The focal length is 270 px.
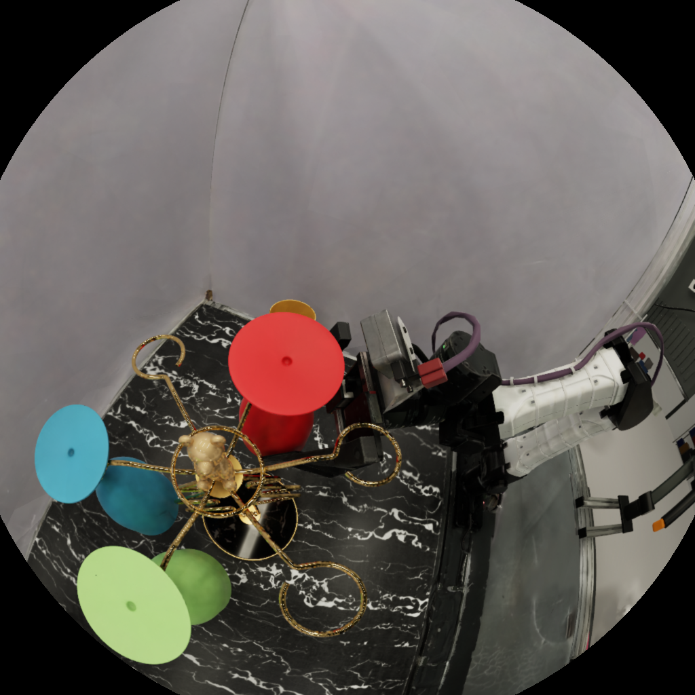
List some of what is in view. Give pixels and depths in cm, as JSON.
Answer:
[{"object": "green wine glass", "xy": [187, 581], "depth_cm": 12.2}, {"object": "gold wine glass rack", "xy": [250, 502], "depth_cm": 13.9}, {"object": "blue wine glass", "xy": [79, 468], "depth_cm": 9.8}]

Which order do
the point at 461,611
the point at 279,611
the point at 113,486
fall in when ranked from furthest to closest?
the point at 461,611
the point at 279,611
the point at 113,486

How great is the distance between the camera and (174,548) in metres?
0.097

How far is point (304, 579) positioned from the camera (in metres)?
0.302

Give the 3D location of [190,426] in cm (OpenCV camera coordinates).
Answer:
(-11.3, 5.7, 16.2)

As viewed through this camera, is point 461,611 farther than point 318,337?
Yes

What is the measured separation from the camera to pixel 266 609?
25.0 centimetres

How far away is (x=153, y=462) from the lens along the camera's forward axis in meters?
0.354

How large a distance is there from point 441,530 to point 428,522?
0.041 metres

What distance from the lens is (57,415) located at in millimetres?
108

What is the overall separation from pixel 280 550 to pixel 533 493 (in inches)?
27.13

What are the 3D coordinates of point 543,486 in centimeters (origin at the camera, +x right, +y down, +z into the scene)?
(53.2, 37.6, 51.3)

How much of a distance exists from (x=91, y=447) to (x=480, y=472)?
570 mm

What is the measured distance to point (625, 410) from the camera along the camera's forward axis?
190 mm

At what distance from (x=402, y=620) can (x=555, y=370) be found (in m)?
0.460

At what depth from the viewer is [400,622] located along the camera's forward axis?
26.7 cm

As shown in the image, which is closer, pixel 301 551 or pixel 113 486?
pixel 113 486

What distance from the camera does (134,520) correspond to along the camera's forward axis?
152 millimetres
